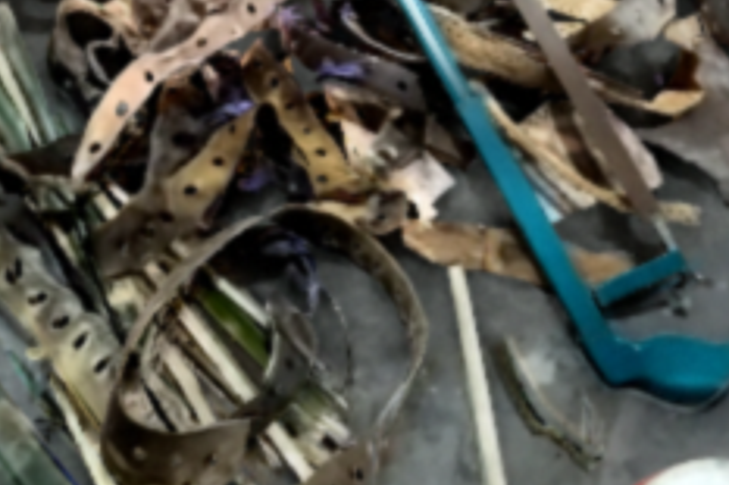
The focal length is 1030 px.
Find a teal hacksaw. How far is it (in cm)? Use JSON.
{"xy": [693, 364], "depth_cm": 77.8}
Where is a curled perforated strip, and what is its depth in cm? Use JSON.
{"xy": [114, 433], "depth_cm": 60.1}
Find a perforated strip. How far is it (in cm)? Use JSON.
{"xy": [48, 314], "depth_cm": 67.5}
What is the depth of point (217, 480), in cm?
62.2
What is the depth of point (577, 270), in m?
0.820
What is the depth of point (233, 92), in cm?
78.9
